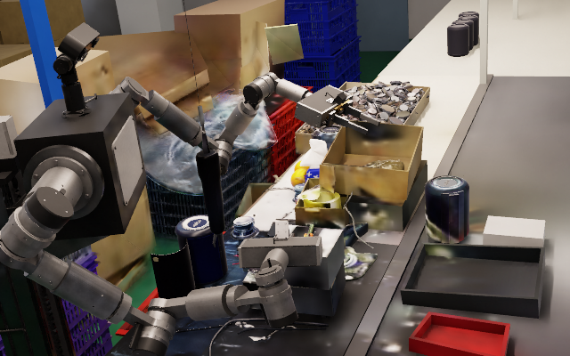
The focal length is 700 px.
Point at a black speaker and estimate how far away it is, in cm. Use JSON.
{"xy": [440, 192], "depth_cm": 173.9}
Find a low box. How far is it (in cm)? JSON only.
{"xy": [362, 208], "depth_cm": 189.4}
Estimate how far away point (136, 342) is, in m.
1.31
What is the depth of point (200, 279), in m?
1.70
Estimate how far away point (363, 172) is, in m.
1.90
